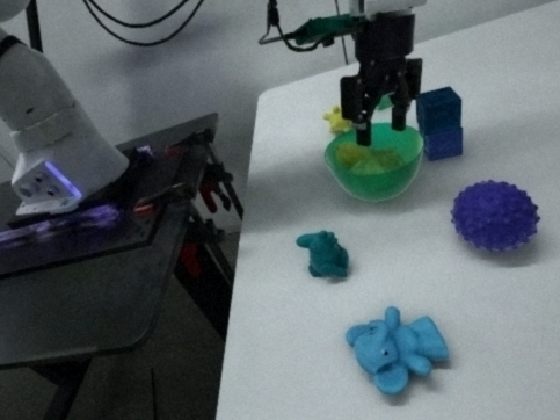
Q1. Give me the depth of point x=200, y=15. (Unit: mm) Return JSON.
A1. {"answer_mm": 952}

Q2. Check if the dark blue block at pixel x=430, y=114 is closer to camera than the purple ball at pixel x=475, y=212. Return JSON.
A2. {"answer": false}

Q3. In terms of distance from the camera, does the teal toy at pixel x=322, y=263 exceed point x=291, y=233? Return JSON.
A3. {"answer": false}

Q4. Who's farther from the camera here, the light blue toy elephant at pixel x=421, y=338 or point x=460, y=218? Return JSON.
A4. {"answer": "point x=460, y=218"}

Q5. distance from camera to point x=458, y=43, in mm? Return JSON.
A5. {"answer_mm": 933}

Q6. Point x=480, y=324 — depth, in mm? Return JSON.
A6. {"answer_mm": 376}

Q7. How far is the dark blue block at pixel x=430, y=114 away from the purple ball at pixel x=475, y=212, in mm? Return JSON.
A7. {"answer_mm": 211}

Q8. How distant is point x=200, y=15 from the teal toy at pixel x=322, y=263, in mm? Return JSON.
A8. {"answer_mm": 911}

